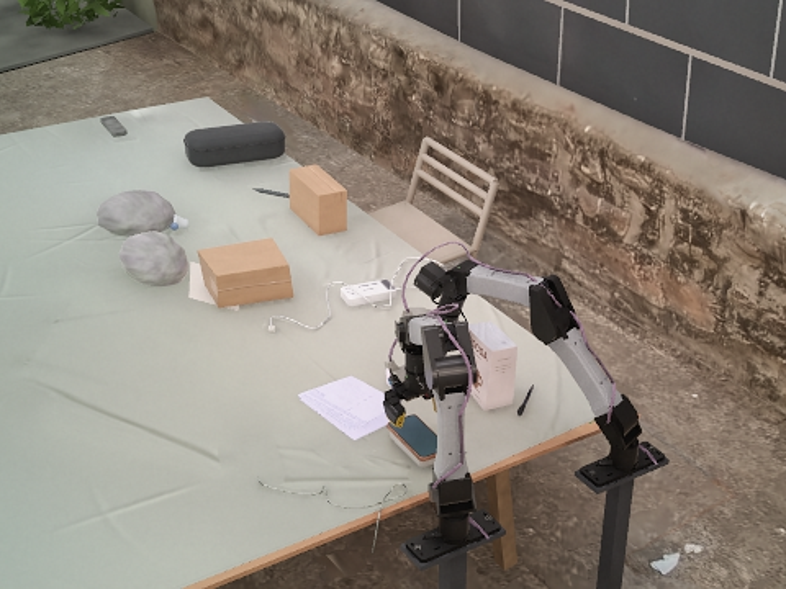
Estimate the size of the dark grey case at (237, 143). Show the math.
Physical size ~ 34.2 cm
Opposite edges: (185, 150), (284, 137)
Apparent size = sqrt((284 - 185)**2 + (150 - 137)**2) = 100 px
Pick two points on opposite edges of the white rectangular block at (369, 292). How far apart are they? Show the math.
Physical size ~ 15.3 cm
Opposite edges: (341, 297), (394, 288)
Apparent size = sqrt((394 - 341)**2 + (297 - 288)**2) = 54 px
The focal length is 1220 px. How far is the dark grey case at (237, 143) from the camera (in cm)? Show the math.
Distance from the camera = focal length * physical size / apparent size = 1220 * 34.2 / 100 = 417.2 cm
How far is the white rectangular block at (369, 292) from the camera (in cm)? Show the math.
Distance from the camera = focal length * physical size / apparent size = 1220 * 15.3 / 54 = 345.7 cm
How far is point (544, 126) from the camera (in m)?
4.225
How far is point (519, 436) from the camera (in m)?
2.858
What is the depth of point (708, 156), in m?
3.764
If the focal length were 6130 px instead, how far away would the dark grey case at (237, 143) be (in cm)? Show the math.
Distance from the camera = focal length * physical size / apparent size = 6130 * 34.2 / 100 = 2096.5 cm
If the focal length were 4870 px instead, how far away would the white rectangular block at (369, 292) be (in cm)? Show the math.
Distance from the camera = focal length * physical size / apparent size = 4870 * 15.3 / 54 = 1379.8 cm
